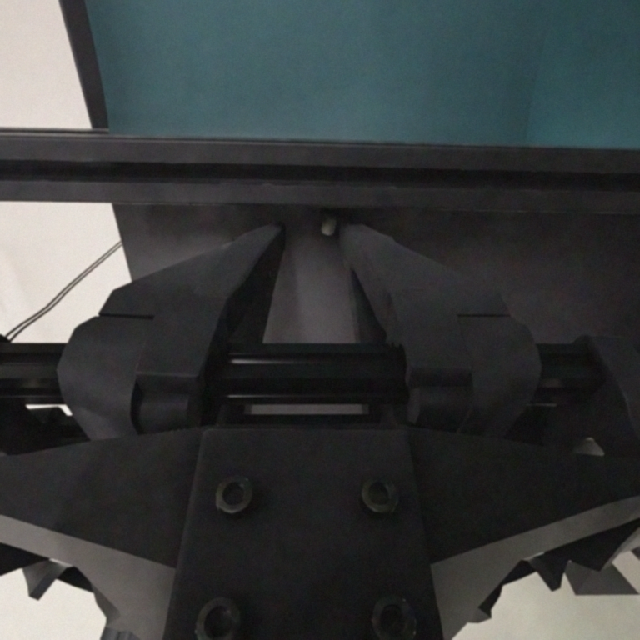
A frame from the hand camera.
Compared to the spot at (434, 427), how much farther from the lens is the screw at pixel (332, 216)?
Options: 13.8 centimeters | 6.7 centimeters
6.7 centimeters

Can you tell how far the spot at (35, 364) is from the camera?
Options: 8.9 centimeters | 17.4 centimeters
8.9 centimeters

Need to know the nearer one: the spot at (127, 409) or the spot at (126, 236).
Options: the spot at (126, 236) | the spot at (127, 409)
the spot at (127, 409)

